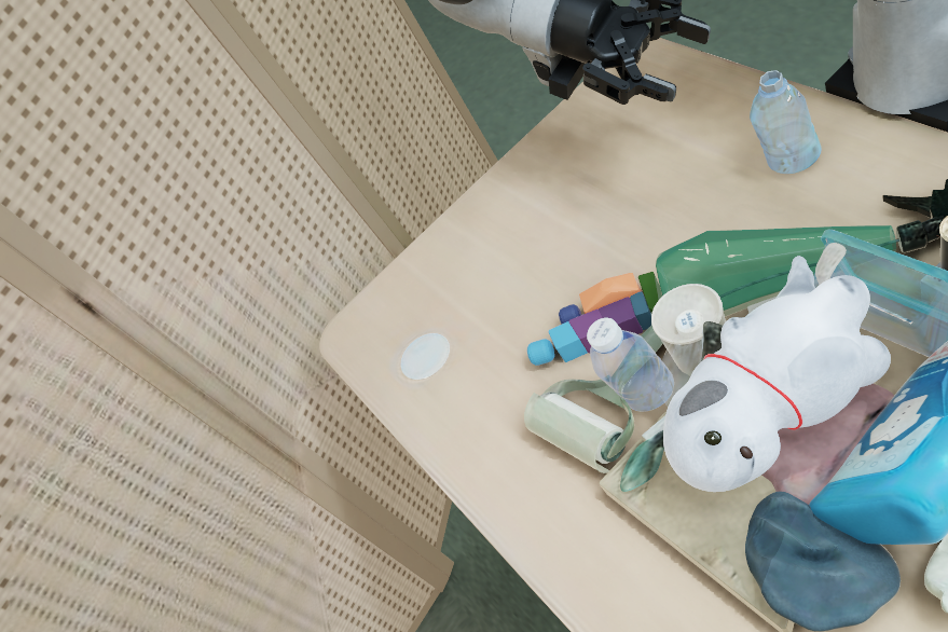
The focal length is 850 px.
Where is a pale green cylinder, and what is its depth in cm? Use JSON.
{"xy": [544, 418], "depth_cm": 92.1}
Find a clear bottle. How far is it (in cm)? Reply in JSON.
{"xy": [773, 123], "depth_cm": 97.0}
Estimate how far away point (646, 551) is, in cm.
84.9
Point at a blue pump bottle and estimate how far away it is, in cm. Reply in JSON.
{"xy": [903, 453], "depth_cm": 70.4}
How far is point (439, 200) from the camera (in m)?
1.775
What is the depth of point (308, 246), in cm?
141.2
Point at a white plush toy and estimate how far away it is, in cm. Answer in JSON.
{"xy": [764, 353], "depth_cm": 74.5}
